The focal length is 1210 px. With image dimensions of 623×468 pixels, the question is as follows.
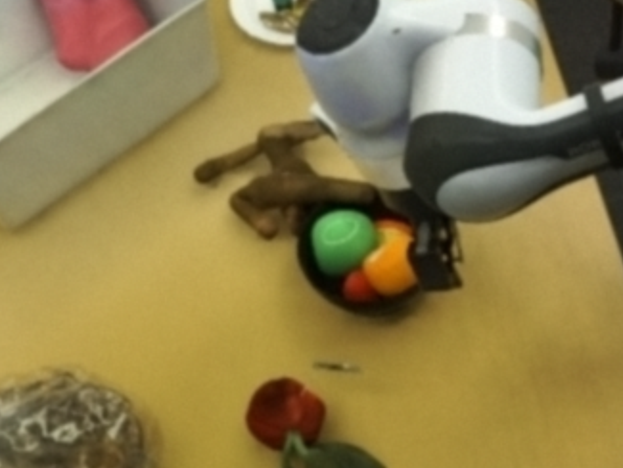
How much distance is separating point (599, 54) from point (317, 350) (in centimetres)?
46.1

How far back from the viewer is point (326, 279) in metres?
1.447

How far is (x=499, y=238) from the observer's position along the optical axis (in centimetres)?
146.5

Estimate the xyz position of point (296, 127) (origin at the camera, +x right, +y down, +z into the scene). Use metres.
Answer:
(-0.019, -0.134, 1.524)

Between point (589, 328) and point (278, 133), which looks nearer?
point (589, 328)

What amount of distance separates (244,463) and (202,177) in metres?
0.400

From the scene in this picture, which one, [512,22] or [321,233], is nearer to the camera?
[512,22]

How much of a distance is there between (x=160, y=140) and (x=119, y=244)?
0.584 feet

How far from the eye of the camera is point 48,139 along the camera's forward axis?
152.4cm

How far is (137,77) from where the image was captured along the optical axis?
1577mm

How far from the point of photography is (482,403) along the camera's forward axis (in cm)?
132.9

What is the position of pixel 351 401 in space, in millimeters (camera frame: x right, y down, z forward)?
(45, 187, 1353)

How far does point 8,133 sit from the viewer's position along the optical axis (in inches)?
57.69

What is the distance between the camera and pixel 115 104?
157.5cm

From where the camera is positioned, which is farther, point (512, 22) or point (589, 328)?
point (589, 328)

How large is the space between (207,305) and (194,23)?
388 mm

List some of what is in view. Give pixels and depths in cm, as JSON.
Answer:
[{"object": "clear bag", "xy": [39, 457], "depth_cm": 123.4}, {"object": "green rounded toy", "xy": [351, 231], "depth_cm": 139.7}, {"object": "white box", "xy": [20, 108], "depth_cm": 172.0}, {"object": "pink cloth", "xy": [89, 0], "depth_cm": 169.1}]

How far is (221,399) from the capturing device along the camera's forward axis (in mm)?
1379
